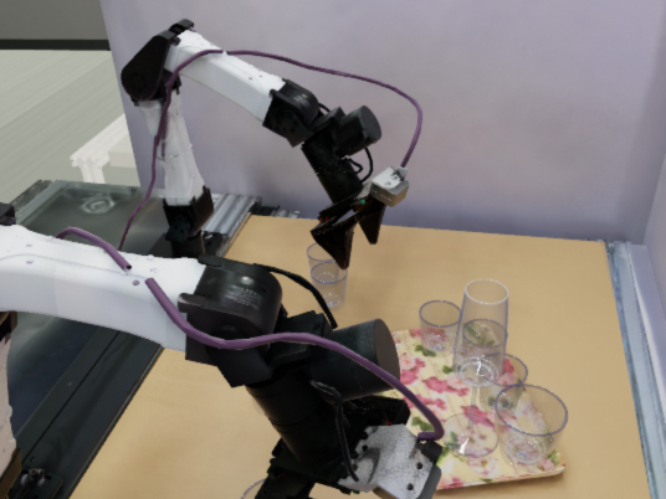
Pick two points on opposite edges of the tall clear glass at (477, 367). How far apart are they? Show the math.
Real size: about 5.9 cm
Endpoints: (452, 366), (503, 370)
Apparent size = sqrt((503 - 452)^2 + (370 - 366)^2) = 51 px
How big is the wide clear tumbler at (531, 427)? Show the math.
Real size: about 10.7 cm
Endpoints: (531, 384), (531, 471)
Apparent size = 471 - 384 = 87 px
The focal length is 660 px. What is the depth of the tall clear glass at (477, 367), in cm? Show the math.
Distance from the camera = focal length * real size / apparent size = 660 * 5.9 / 51 = 76.4 cm
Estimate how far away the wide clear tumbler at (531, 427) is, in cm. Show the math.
Distance from the camera = focal length * real size / apparent size = 660 * 10.7 / 87 = 81.2 cm
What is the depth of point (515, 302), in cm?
112.2
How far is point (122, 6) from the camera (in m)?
1.35
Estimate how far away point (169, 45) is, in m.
1.00
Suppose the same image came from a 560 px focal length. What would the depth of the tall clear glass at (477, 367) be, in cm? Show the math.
Distance from the camera = focal length * real size / apparent size = 560 * 5.9 / 51 = 64.8 cm
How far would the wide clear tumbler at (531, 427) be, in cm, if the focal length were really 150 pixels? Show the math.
Distance from the camera = focal length * real size / apparent size = 150 * 10.7 / 87 = 18.4 cm
